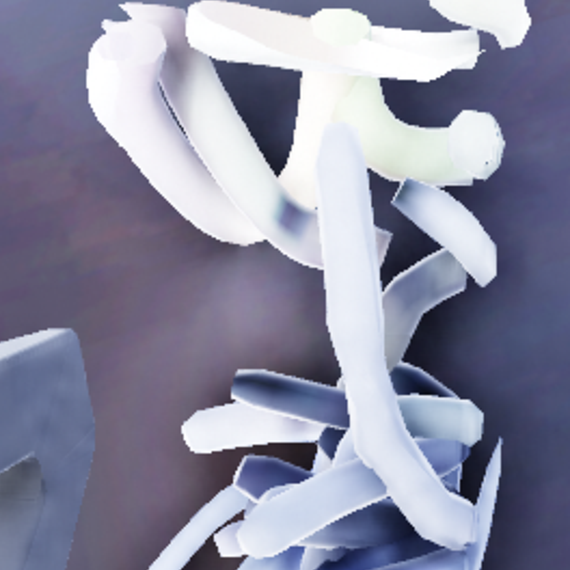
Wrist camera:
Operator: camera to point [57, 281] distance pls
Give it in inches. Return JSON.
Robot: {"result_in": 8.0}
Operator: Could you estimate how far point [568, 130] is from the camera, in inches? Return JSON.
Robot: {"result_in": 7.8}
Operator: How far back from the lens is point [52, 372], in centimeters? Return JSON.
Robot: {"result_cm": 10.1}
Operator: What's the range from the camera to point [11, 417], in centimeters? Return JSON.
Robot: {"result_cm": 9.2}
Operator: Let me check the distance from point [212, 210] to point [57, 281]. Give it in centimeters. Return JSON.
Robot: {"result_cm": 3.6}
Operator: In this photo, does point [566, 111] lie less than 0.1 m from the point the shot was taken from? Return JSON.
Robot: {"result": false}
